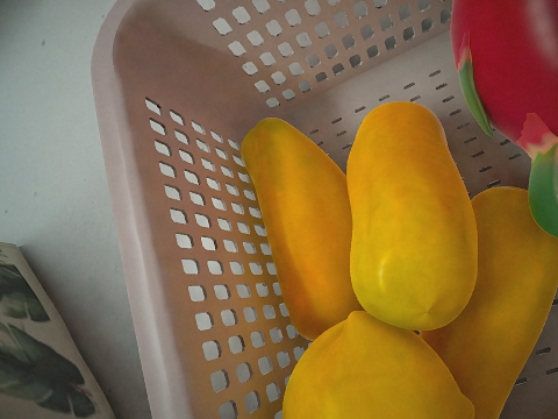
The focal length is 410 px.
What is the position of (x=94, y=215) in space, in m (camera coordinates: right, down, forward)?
(-0.129, 0.004, 0.299)

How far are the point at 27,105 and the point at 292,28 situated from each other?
0.844 ft

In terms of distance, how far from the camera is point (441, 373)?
0.128 m

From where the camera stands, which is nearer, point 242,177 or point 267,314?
point 267,314

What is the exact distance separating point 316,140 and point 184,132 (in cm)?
8.5

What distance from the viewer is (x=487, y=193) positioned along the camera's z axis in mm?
174

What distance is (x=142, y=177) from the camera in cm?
15.7

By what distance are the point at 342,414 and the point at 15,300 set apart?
22.3 cm

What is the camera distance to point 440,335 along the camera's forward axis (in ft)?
0.540

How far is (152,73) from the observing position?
0.191 metres

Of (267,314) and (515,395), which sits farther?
(267,314)

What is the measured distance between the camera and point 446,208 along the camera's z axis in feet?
0.441

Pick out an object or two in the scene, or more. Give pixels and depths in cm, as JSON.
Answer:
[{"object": "plastic basket", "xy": [151, 69], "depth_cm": 19.1}, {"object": "yellow elongated food", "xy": [393, 272], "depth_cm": 12.9}]

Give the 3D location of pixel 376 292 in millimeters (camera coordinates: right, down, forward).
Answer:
(32, 27, 132)

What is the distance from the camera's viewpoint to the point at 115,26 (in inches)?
7.01

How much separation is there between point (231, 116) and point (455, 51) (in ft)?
0.397

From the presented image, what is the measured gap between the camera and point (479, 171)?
0.212 meters

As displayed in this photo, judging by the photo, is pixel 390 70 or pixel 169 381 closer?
pixel 169 381
